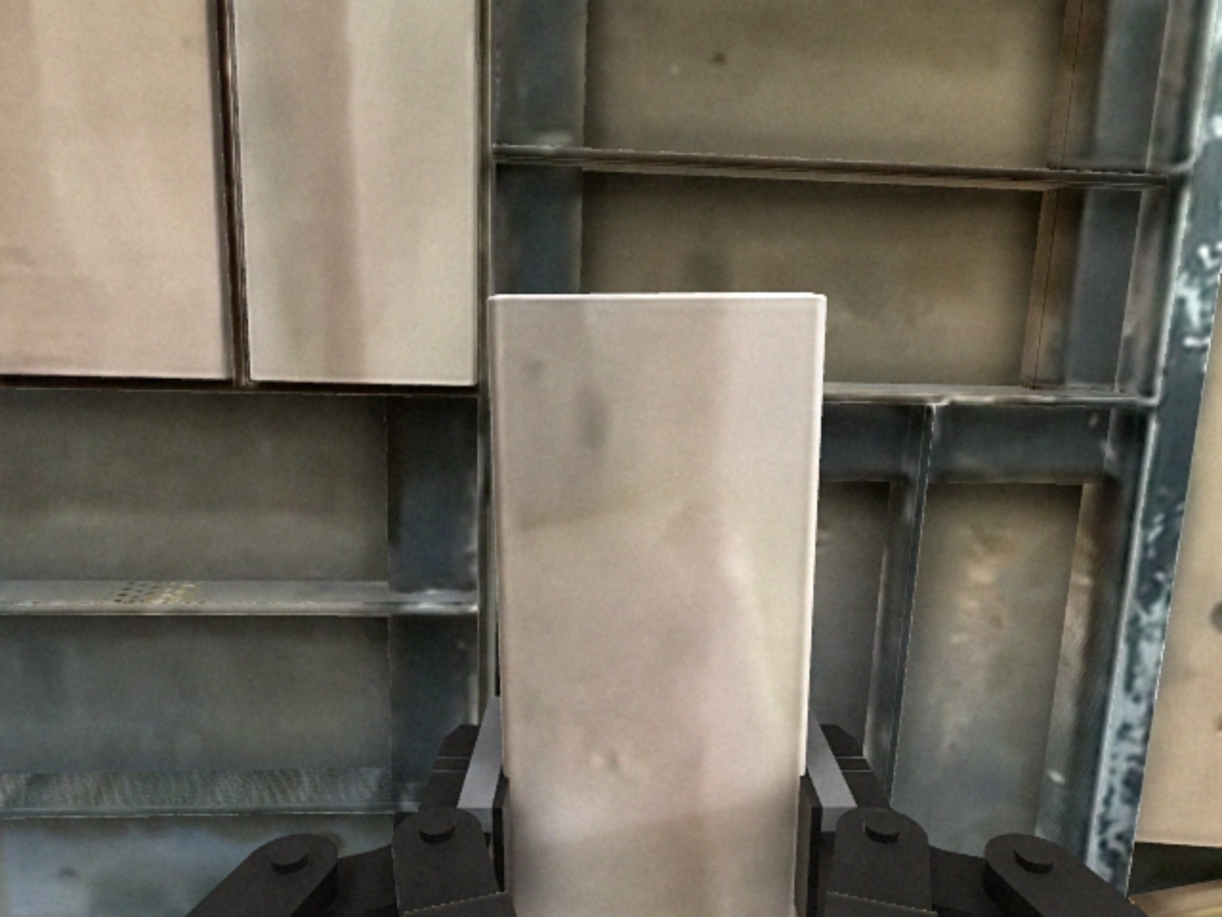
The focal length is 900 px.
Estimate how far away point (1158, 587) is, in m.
0.201
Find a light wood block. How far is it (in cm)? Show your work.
Location: (697, 734)
Opposite edges: (498, 604), (812, 604)
Span in the image = 812 - 498 = 314 px
Real span ~ 4.6 cm
Depth = focal length * real span / span in the image = 900 * 4.6 / 314 = 13.2 cm
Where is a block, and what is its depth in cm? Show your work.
Location: (400, 153)
Opposite edges: (242, 192), (476, 192)
Span in the image = 476 - 242 = 234 px
Real span ~ 4.5 cm
Depth = focal length * real span / span in the image = 900 * 4.5 / 234 = 17.3 cm
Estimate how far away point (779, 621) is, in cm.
13.2
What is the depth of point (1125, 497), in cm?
20.2
